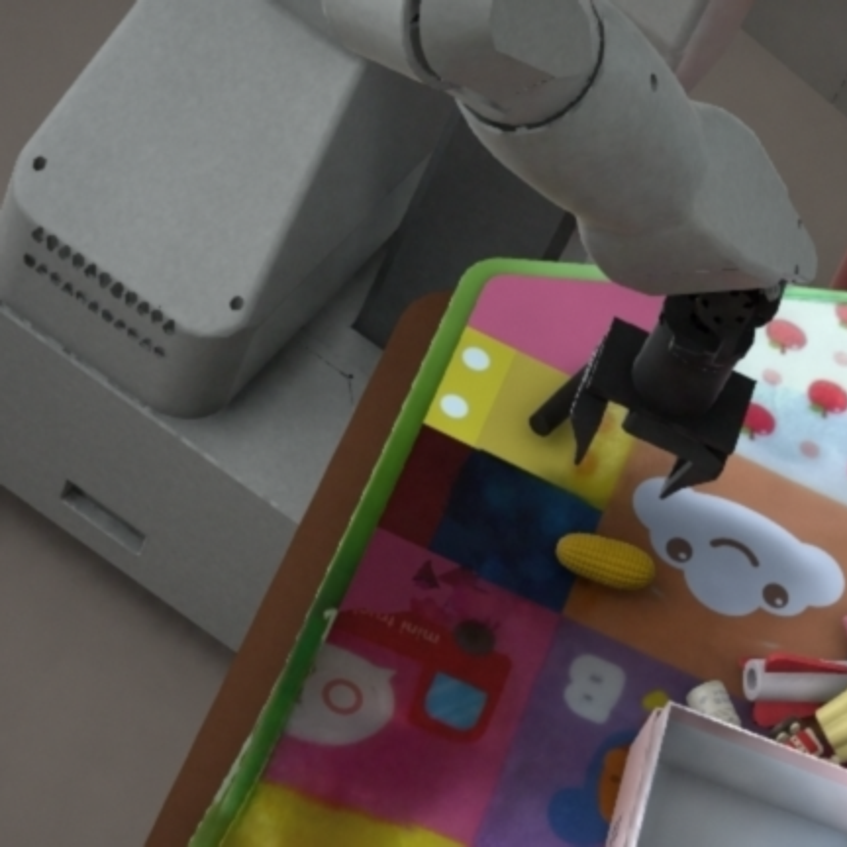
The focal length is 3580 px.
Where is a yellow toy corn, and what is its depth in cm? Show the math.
Pixel: (636, 571)
Opposite edges: (559, 544), (653, 576)
Span in the image = √((653 - 559)² + (576 - 544)²) = 99 px
Real span ≈ 6.7 cm
Distance from the camera = focal length · real span / span in the image = 3580 · 6.7 / 99 = 242.3 cm
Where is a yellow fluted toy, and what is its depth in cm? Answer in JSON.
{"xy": [844, 724], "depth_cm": 235.7}
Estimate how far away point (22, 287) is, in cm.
269.2
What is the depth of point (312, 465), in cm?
273.1
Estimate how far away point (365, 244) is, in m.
2.828
